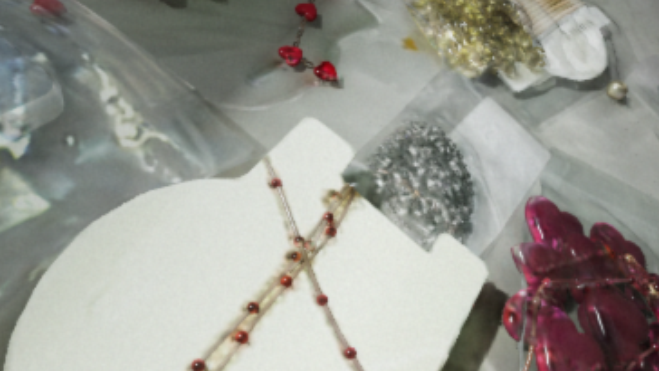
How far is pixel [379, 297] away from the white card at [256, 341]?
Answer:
2.4 centimetres
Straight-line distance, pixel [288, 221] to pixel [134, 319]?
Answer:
3.0 centimetres
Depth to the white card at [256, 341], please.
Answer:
7.5 centimetres
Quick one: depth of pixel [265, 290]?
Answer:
7.9 centimetres
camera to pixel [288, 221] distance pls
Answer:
8.6 centimetres
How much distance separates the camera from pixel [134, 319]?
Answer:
7.1 centimetres
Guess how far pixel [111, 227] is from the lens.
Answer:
7.6 centimetres
